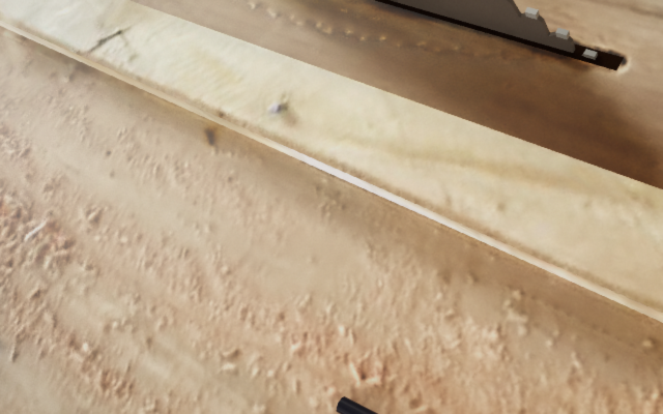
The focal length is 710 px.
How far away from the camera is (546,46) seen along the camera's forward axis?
0.386 m

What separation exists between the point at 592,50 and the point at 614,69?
0.017 metres

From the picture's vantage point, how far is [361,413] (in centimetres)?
35.3

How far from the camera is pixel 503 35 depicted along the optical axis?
1.306 feet

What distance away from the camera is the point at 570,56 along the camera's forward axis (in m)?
0.378

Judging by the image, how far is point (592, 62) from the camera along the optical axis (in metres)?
0.372

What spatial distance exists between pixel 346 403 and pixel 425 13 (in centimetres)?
23.0

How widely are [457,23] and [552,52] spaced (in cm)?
6.0

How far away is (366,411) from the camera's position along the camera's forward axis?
0.354 m

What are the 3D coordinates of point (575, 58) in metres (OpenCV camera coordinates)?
(0.130, -0.079, 0.377)

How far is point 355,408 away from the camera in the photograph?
0.356 meters

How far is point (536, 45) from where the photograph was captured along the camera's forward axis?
38.8 cm

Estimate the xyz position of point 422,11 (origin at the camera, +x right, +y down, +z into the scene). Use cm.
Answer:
(5.5, -11.7, 42.5)

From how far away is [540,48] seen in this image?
387 millimetres

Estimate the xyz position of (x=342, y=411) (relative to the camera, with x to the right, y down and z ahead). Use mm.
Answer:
(6, 104, 358)
